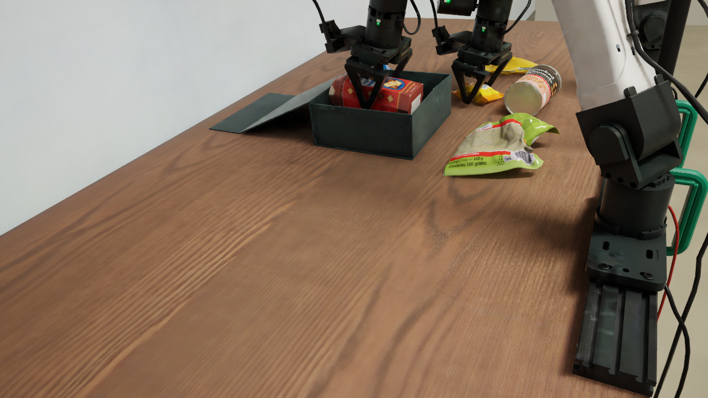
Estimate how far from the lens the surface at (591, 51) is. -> 19.5 in.
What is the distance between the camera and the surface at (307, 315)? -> 20.6 in.
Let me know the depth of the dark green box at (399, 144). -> 31.3 in.
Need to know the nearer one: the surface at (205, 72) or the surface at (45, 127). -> The surface at (45, 127).
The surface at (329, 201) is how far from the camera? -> 28.0 in.
